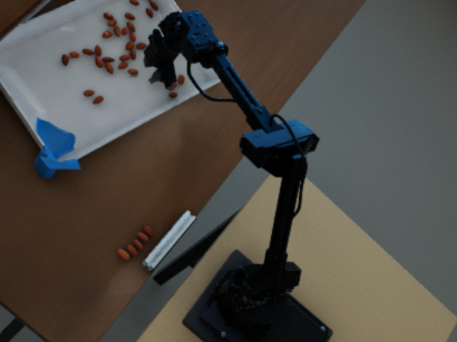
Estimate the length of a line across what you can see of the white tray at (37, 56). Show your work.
Physical size ≈ 24.5 cm
Edge pixels: (65, 4), (128, 131)
Apparent size = √((128 - 65)² + (131 - 4)²) = 142 px
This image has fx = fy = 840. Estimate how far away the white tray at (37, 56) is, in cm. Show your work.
Distance from the camera = focal length × physical size / apparent size = 840 × 24.5 / 142 = 144.9 cm
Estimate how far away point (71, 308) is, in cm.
129.4
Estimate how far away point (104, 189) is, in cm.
138.0
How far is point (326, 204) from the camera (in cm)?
158.9
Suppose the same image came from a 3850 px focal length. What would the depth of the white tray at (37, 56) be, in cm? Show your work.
Distance from the camera = focal length × physical size / apparent size = 3850 × 24.5 / 142 = 664.3 cm
